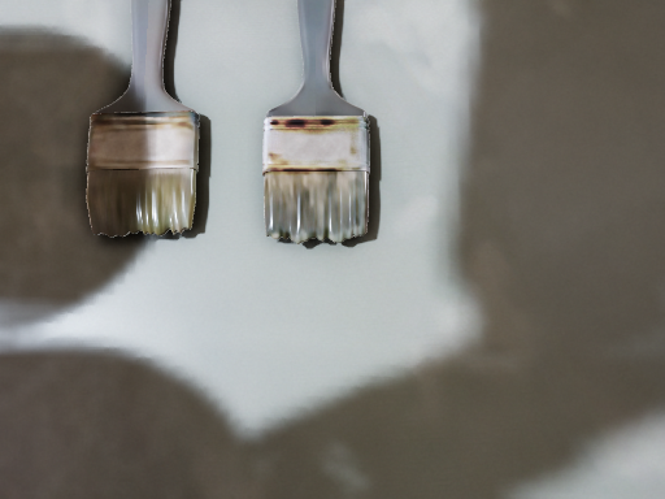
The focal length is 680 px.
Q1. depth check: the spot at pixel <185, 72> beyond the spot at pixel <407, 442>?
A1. yep

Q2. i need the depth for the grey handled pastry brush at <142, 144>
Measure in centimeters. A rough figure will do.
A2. 39 centimeters

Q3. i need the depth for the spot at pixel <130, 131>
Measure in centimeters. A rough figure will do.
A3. 39 centimeters

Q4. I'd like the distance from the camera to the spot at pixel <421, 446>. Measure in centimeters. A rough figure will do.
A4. 36 centimeters

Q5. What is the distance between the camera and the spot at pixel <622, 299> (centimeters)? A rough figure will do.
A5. 38 centimeters

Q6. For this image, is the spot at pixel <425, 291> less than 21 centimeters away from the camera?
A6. nope

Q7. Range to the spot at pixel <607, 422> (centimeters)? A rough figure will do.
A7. 36 centimeters

